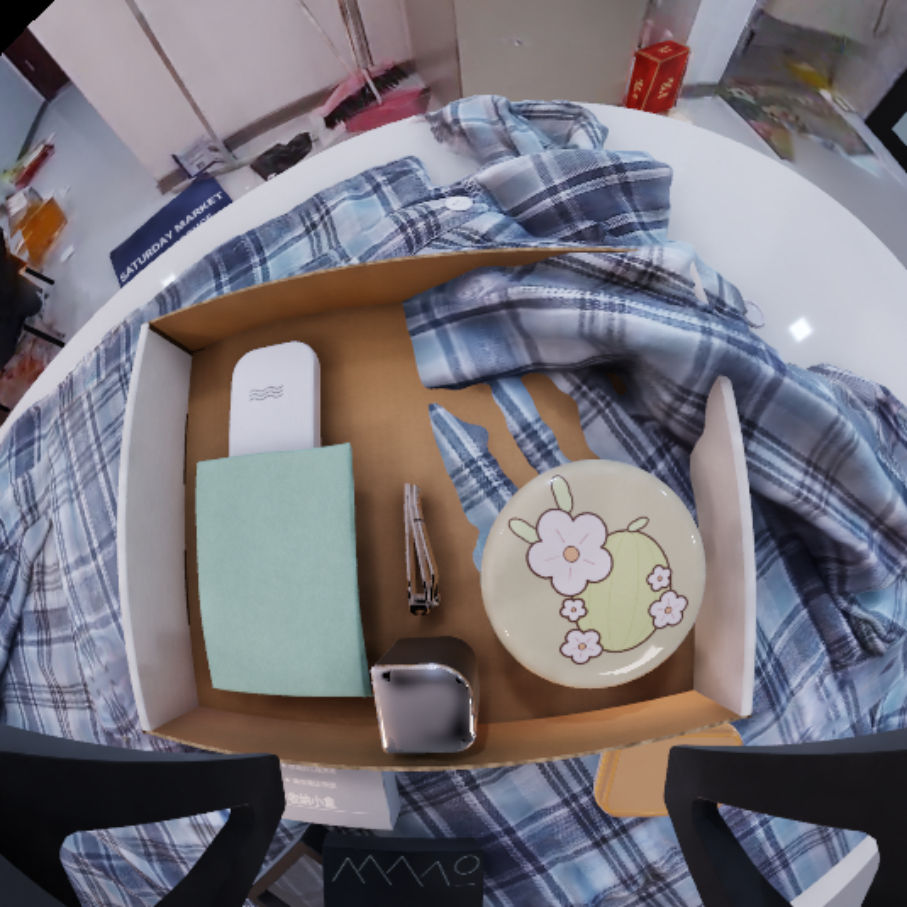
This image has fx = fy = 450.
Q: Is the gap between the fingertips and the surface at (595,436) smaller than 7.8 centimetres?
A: No.
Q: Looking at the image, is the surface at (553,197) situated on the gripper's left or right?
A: Right.
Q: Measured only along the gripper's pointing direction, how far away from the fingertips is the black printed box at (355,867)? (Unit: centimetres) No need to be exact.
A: Roughly 7 centimetres.
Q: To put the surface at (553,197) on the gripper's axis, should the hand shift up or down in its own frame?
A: Up.
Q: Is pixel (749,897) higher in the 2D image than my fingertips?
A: No.
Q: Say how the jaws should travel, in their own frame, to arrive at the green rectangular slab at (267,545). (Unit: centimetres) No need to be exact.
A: 8 centimetres to the left, 5 centimetres up and 7 centimetres forward.
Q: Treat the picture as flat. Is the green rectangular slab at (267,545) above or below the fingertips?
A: Above.
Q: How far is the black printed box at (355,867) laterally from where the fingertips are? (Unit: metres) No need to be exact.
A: 0.05 metres to the left.
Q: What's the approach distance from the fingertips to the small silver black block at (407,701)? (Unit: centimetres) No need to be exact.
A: Roughly 5 centimetres.
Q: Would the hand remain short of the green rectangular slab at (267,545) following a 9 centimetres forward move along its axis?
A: No.
